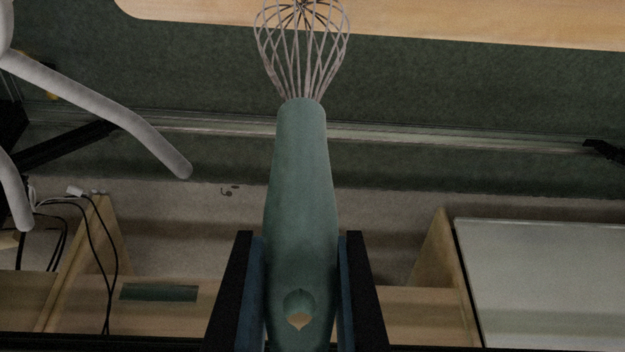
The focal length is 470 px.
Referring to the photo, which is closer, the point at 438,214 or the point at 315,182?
the point at 315,182

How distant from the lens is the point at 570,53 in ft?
4.139

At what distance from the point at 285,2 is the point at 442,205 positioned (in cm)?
132.1

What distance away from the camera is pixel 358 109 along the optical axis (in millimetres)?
1392

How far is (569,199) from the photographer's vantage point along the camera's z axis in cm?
168.4

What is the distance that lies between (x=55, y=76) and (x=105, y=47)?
4.261ft

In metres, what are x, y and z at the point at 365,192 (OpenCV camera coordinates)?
(0.185, 0.057, 1.652)

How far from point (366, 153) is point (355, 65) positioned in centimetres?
33.4

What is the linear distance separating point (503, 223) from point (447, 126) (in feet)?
1.403

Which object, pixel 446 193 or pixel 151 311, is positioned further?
pixel 446 193

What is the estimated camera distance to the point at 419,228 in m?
1.802

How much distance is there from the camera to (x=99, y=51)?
1.252m

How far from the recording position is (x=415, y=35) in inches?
21.41

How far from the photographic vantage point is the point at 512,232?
5.178 ft

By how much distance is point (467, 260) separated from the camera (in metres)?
1.496

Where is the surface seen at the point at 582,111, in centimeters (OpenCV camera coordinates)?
(80.3, -19.1, 140.1)

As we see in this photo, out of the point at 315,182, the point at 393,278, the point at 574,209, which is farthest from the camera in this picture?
the point at 393,278
